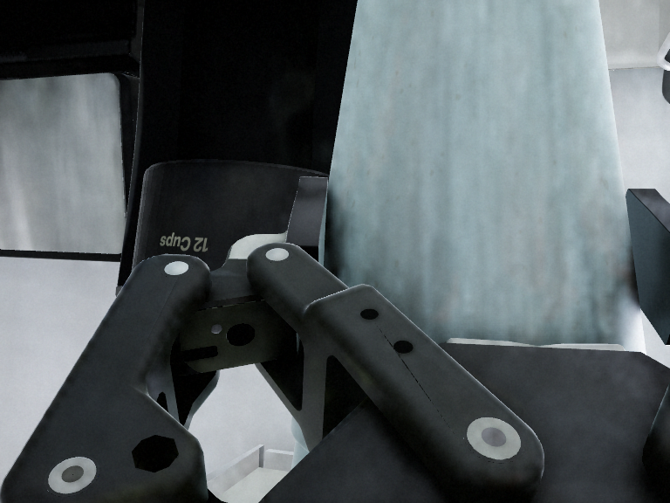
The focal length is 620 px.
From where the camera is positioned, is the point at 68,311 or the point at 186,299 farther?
the point at 68,311

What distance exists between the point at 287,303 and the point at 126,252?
1.333ft

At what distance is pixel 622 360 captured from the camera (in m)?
0.09

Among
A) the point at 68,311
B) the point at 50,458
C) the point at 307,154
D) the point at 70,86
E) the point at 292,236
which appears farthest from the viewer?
the point at 68,311

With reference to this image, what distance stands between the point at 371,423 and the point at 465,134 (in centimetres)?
6.6

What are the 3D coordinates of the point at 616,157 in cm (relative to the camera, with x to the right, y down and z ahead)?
(6.2, -2.1, 13.6)

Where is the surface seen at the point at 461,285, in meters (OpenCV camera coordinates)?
(0.024, 0.006, 0.120)

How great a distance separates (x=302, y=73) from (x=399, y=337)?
0.46 metres

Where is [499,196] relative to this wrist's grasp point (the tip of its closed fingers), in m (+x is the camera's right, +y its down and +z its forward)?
(-0.002, 0.005, -0.043)

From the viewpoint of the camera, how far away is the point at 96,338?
92 millimetres

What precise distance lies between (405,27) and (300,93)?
1.299 feet

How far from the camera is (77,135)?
1.865 ft

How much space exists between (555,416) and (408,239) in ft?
0.17

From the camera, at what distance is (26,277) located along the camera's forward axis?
2.515ft

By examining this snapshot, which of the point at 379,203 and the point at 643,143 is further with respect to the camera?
the point at 643,143

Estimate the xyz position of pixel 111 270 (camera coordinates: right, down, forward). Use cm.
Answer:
(-26.4, 2.2, 73.2)

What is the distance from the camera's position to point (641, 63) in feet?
1.86

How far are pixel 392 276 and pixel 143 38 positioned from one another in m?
0.43

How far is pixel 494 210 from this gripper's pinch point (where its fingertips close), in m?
0.04

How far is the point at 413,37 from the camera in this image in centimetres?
13.2

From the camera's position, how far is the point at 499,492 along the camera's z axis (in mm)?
65

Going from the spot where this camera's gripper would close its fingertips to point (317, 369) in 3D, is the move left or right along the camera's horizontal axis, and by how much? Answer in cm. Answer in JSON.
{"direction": "left", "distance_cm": 3.7}

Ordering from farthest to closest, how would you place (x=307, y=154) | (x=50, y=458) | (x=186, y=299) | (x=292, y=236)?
1. (x=307, y=154)
2. (x=292, y=236)
3. (x=186, y=299)
4. (x=50, y=458)

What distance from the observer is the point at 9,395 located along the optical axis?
76.3 centimetres

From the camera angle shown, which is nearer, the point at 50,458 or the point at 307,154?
the point at 50,458

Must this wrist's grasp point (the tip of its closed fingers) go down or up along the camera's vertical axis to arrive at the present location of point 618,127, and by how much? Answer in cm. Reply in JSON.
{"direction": "up", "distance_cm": 9.9}

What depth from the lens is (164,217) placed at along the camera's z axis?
38.9 cm
